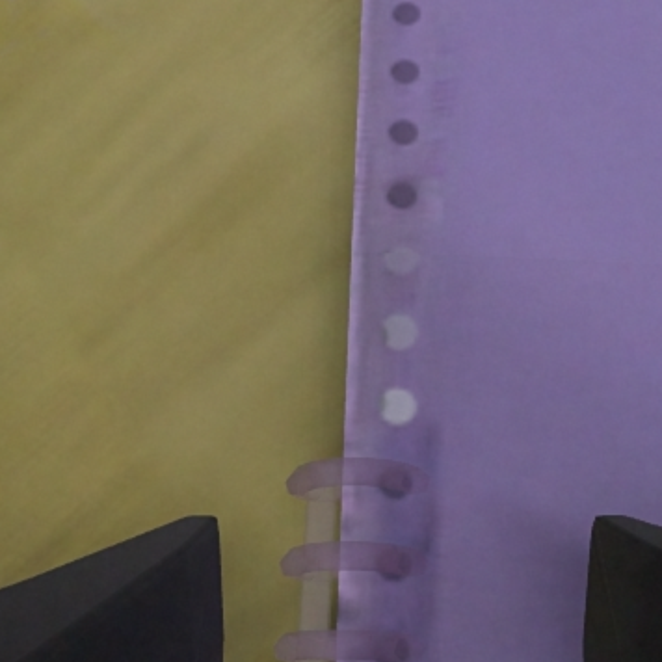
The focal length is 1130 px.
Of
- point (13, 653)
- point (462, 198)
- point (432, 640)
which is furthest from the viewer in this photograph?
point (462, 198)

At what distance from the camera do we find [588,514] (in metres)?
0.13

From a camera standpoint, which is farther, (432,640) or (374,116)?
(374,116)

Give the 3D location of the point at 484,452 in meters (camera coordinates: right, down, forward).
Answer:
(0.018, 0.015, 0.134)

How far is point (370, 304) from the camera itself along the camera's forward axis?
0.463ft

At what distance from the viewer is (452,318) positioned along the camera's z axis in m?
0.14

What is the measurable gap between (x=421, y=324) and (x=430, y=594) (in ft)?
0.11

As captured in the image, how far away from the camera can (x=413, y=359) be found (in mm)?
138

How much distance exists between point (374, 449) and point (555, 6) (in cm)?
6.9

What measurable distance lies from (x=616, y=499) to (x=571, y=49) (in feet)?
0.21

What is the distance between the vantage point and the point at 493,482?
0.13 metres

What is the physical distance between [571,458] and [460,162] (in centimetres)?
4.2

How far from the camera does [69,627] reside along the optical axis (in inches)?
1.99

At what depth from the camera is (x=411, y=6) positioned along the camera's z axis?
158 mm

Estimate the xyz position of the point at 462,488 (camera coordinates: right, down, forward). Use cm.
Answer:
(1.5, 1.9, 13.3)

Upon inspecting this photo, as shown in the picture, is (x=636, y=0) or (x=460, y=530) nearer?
(x=460, y=530)

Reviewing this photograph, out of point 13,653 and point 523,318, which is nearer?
point 13,653

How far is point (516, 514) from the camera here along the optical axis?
131mm

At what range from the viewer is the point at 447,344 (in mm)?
139

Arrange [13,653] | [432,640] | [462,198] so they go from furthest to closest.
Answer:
[462,198] → [432,640] → [13,653]

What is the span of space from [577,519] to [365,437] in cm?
2.7

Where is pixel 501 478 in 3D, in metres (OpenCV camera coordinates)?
(0.020, 0.017, 0.133)
